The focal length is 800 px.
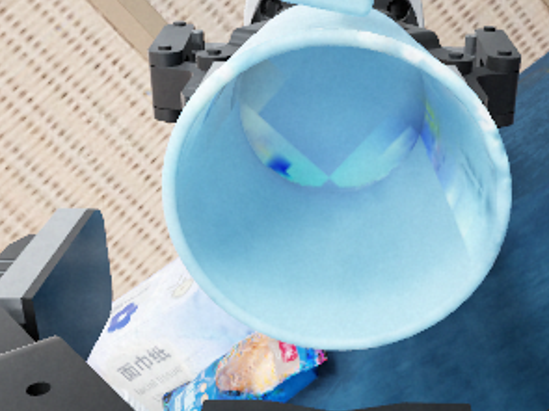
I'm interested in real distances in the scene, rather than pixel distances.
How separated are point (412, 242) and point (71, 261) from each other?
0.115m

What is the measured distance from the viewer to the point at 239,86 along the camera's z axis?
0.870 ft

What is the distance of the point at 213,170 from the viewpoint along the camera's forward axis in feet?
0.729

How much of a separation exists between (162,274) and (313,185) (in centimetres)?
50.6

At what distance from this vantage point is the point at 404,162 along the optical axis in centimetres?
27.0

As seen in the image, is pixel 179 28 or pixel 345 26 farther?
pixel 179 28

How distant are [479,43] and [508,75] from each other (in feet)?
0.111

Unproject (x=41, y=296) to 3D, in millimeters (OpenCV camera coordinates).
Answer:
(-34, 13, 118)

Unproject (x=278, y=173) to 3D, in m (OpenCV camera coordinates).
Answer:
(0.001, -0.011, 0.278)

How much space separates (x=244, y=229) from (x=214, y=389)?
407 millimetres

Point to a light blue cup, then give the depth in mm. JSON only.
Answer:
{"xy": [322, 185], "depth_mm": 278}

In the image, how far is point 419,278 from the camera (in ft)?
0.663

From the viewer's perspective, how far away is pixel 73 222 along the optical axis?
0.139 metres

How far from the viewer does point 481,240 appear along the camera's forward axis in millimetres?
182

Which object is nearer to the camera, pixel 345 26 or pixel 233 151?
pixel 345 26

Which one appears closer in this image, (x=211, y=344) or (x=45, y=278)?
(x=45, y=278)

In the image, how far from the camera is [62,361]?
8.7 centimetres

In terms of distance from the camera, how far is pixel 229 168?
24.1 centimetres
